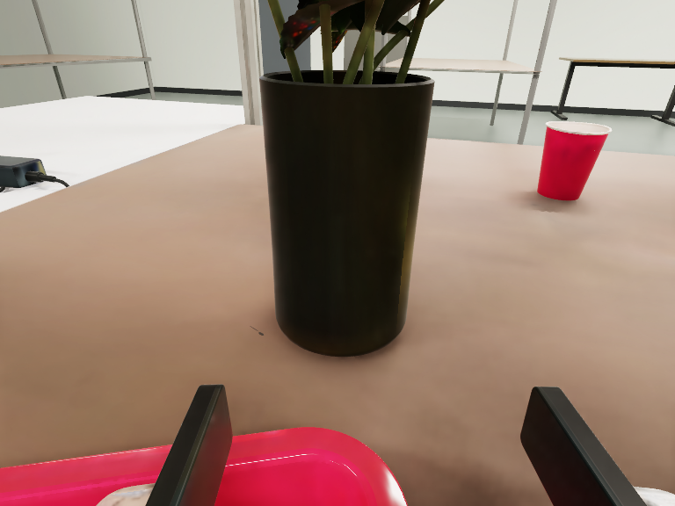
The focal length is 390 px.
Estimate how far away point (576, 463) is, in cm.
8.8
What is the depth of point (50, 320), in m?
0.28
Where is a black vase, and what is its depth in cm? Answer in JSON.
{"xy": [351, 273], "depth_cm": 21.8}
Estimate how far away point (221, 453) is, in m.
0.10
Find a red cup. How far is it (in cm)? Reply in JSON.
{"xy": [562, 162], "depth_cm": 48.5}
